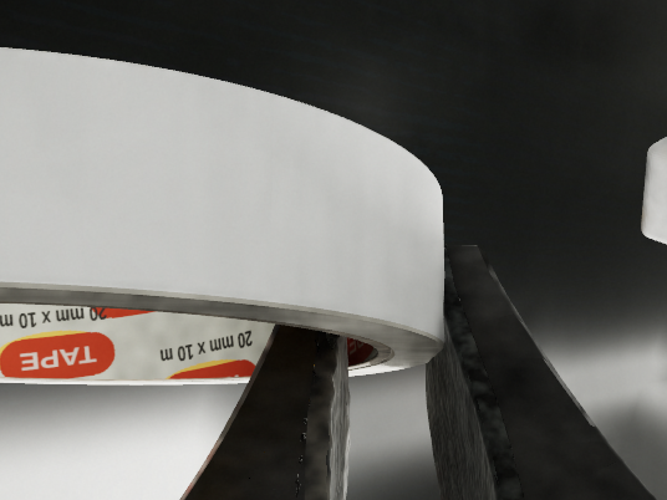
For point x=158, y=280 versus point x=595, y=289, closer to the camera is point x=158, y=280.
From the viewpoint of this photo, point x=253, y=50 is 197 millimetres away.
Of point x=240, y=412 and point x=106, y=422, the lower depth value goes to point x=240, y=412.
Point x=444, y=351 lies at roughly 99 millimetres from the camera.
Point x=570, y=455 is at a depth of 79 millimetres.
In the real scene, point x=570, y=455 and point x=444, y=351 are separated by 23 millimetres, point to point.
